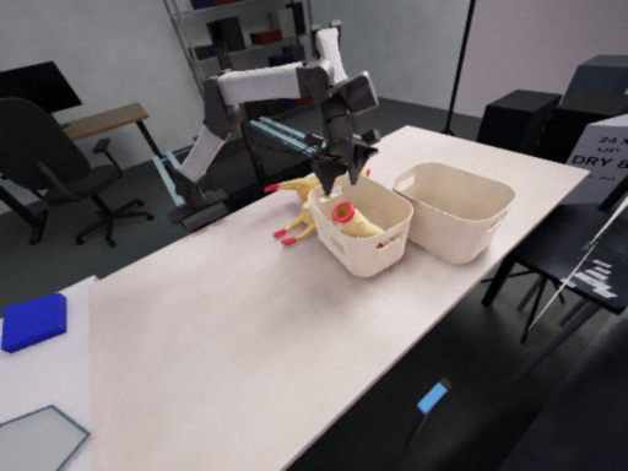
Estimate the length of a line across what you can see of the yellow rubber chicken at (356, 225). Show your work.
True size ~ 9.2 cm
Edges: (336, 207), (369, 236)
Size in pixels = sqrt((369 - 336)**2 + (236 - 207)**2) = 44 px
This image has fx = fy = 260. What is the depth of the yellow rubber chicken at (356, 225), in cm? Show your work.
Distance from the camera = focal length * true size / size in pixels = 260 * 9.2 / 44 = 54.4 cm
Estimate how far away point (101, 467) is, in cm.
42.4
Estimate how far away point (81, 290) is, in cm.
74.2
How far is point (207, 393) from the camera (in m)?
0.48
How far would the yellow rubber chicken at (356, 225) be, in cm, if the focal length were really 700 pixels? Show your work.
Distance from the camera = focal length * true size / size in pixels = 700 * 9.2 / 44 = 146.4 cm
